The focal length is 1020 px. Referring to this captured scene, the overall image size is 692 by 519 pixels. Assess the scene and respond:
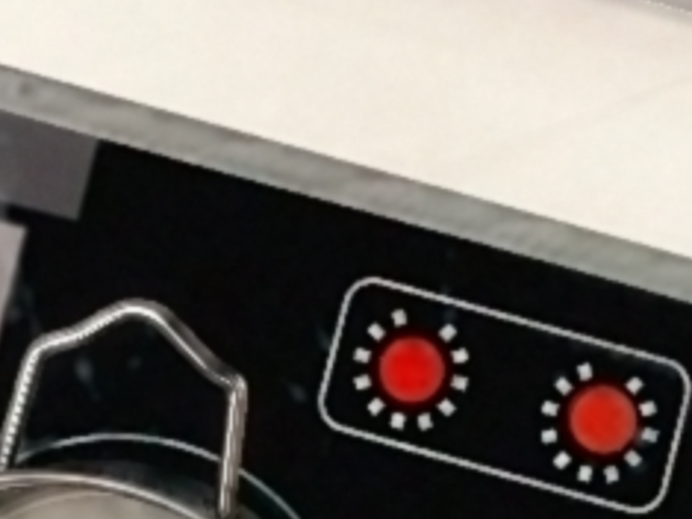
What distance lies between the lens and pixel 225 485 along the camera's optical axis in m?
0.156

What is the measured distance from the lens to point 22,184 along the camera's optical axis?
0.193 m

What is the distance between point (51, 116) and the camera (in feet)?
0.629

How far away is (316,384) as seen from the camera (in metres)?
0.195

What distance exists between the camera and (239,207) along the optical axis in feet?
0.633

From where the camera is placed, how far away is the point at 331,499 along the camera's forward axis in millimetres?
197

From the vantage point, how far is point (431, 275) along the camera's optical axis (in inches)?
7.63

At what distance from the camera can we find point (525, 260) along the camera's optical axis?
194mm

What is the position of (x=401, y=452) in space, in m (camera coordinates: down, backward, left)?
(0.036, -0.196, -0.011)

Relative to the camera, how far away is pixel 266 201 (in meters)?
0.193
